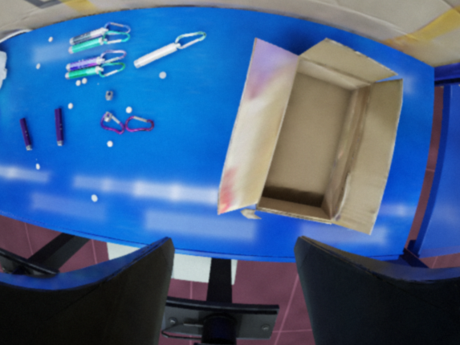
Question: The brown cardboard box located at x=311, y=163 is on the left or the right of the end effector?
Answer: right

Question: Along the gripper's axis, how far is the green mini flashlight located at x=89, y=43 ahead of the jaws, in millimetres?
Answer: 283 mm

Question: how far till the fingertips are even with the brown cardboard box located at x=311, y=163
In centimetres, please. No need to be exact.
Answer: 21 cm

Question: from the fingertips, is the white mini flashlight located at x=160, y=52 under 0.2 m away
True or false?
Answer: false

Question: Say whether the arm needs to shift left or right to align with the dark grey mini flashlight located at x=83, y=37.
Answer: left

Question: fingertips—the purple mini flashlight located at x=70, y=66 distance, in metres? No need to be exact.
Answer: 0.38 m

